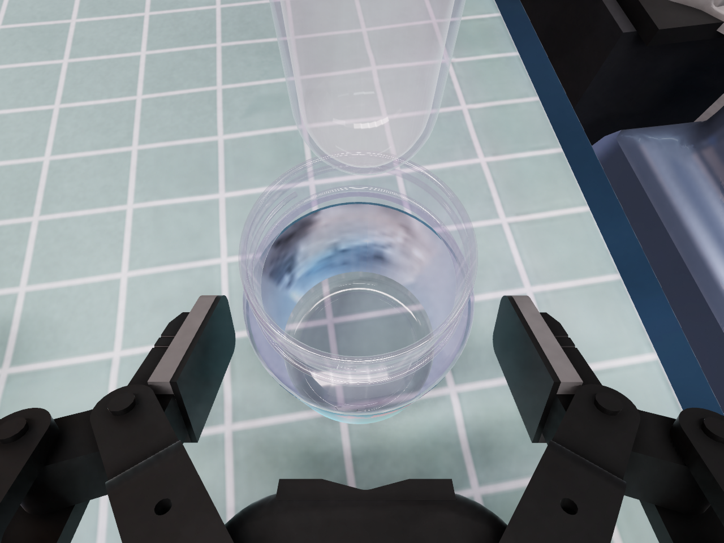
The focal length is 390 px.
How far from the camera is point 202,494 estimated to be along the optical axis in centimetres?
6.1

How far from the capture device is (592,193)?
21.5 cm

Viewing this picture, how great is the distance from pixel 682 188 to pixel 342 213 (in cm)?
26.6

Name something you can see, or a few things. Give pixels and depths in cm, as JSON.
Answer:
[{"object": "clear plastic cup", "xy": [373, 234], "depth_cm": 14.5}]

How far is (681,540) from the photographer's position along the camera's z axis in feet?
0.255

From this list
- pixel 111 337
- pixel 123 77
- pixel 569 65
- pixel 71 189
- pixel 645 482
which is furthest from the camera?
pixel 569 65

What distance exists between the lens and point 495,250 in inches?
7.77

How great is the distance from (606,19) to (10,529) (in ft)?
1.279

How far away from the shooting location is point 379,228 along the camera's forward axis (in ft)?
0.460

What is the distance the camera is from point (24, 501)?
7.9 centimetres

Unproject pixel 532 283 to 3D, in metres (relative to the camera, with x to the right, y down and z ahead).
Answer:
(0.082, 0.006, 0.190)

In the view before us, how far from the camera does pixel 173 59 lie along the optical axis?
0.250 m

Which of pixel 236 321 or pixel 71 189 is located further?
pixel 71 189

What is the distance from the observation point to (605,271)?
19.3 centimetres

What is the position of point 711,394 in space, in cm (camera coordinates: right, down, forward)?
(15.4, 5.4, 17.3)

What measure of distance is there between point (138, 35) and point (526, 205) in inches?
10.55

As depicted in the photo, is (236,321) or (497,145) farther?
(497,145)

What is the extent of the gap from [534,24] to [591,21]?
0.083 metres
